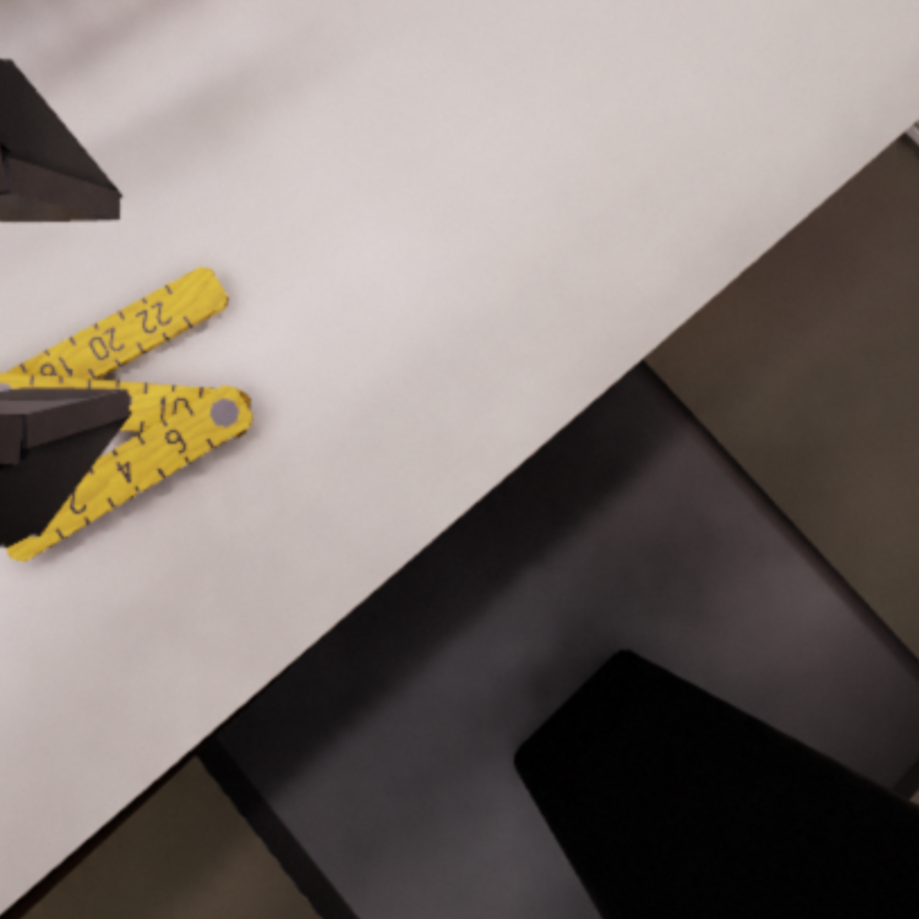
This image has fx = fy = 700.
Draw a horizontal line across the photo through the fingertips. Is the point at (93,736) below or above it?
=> Below.
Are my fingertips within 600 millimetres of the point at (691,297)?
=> Yes.
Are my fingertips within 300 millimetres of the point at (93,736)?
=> Yes.
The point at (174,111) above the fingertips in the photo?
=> Yes.
